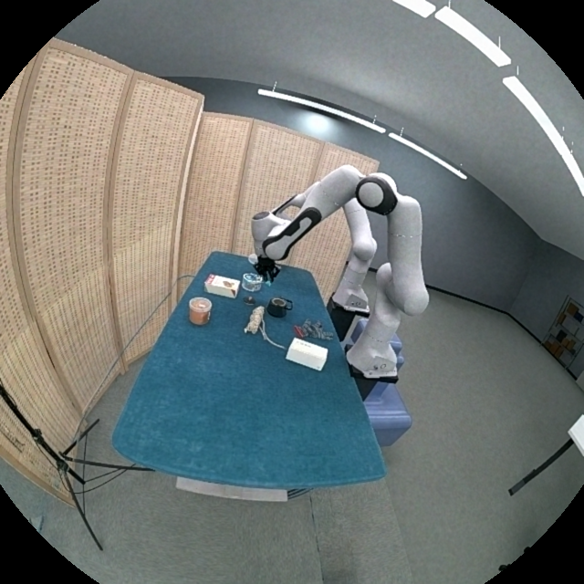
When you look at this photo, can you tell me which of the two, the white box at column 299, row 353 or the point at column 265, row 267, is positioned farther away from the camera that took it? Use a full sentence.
Measured from the camera, the farther of the white box at column 299, row 353 and the point at column 265, row 267 is the point at column 265, row 267.
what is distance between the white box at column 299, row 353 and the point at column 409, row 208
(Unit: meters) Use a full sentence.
The distance separating the white box at column 299, row 353 and the point at column 409, row 208 is roughly 0.580 m.
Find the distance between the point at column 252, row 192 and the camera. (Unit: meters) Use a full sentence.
Looking through the camera, the point at column 252, row 192 is about 1.712 m away.
